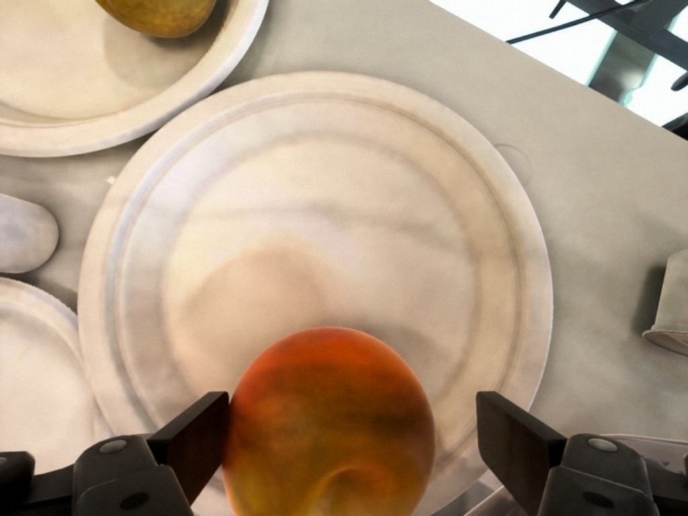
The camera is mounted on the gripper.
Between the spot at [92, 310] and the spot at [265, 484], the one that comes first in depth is the spot at [265, 484].
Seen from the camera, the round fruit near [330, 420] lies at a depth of 8.1 cm.
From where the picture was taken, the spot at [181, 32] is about 16.1 cm away.
